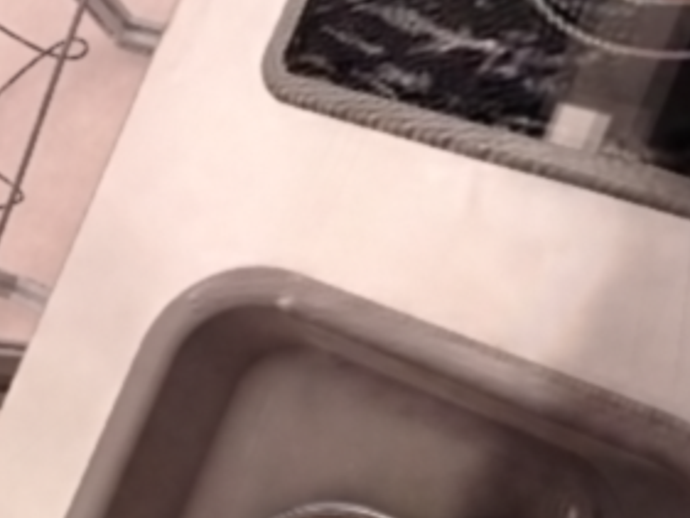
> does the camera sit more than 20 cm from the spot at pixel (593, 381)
No.
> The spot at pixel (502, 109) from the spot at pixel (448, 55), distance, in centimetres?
~2.4 cm.
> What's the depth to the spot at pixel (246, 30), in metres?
~0.179 m.
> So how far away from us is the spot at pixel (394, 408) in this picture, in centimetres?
~18.7 cm.
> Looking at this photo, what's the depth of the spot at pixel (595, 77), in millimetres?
~148 mm.
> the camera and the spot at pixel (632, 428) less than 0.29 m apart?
Yes.
